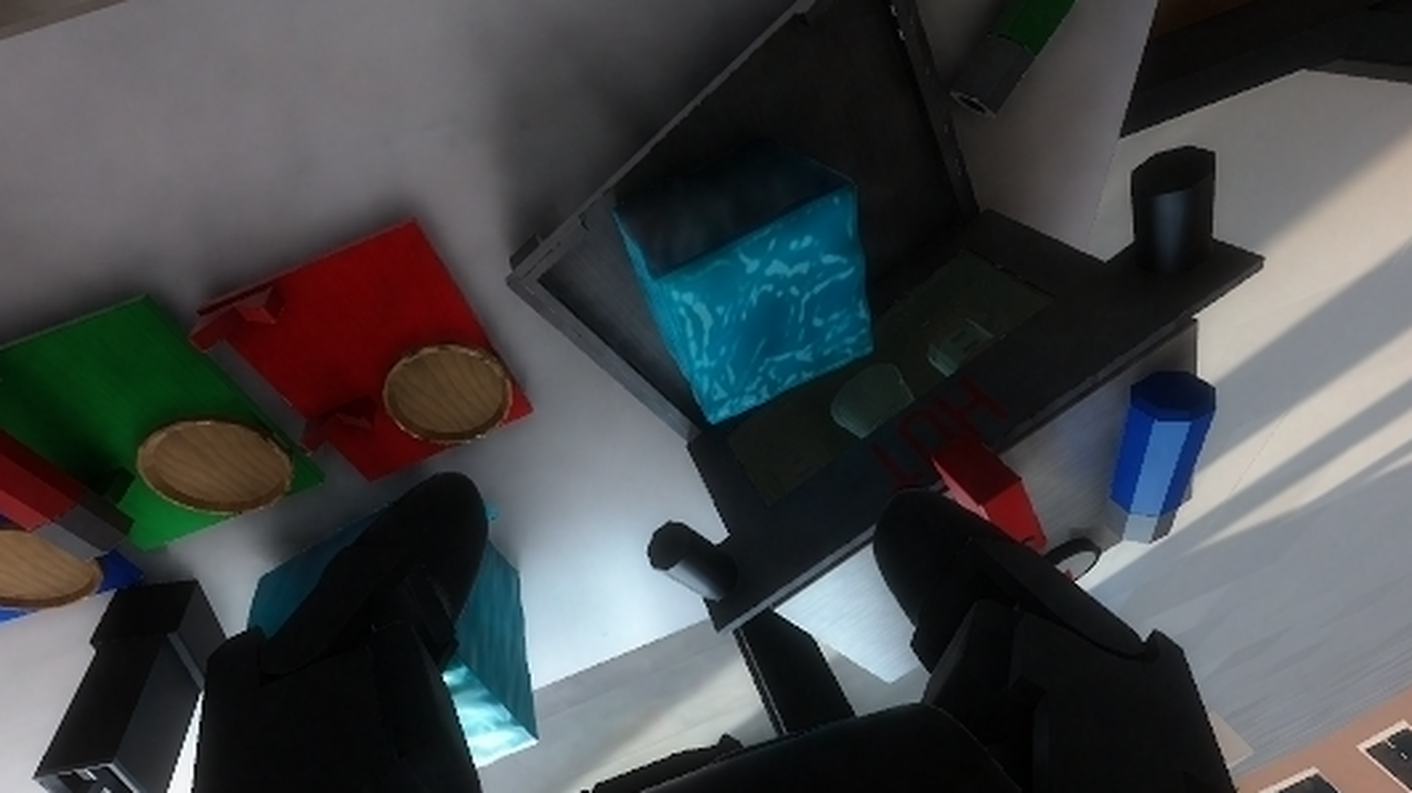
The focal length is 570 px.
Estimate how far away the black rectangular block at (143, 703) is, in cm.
24.4
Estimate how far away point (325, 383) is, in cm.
21.5
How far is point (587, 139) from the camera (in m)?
0.195
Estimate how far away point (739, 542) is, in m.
0.212
